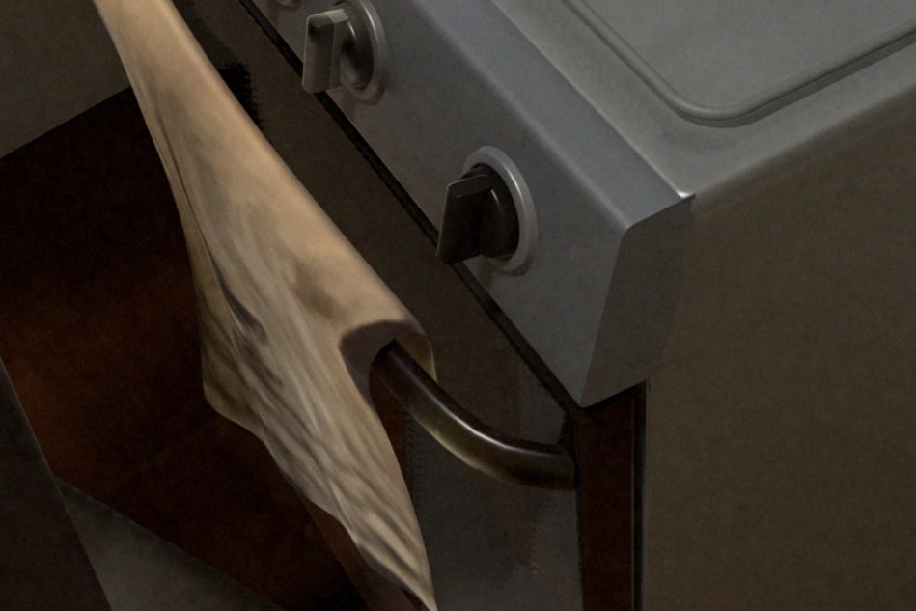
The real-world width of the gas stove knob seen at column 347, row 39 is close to 2.9 cm.
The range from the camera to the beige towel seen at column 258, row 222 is 82.2 cm.
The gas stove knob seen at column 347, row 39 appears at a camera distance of 74.7 cm.
